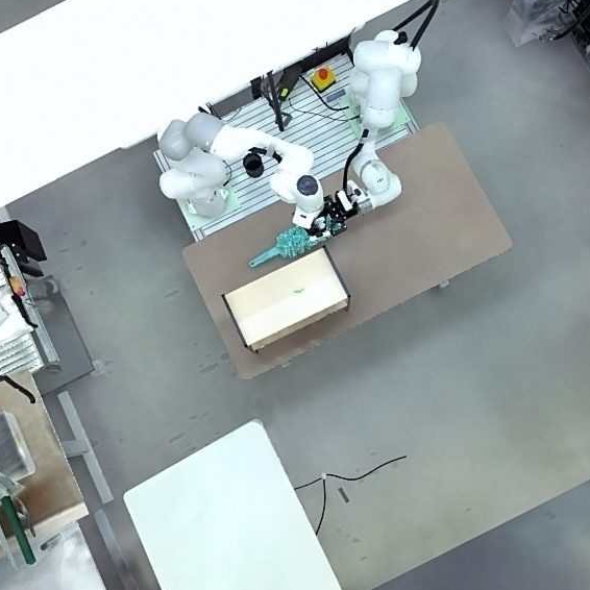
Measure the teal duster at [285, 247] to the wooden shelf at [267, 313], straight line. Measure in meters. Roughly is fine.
0.4 m

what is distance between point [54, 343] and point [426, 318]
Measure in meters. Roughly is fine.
1.9 m

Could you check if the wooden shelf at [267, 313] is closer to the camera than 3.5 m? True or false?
true

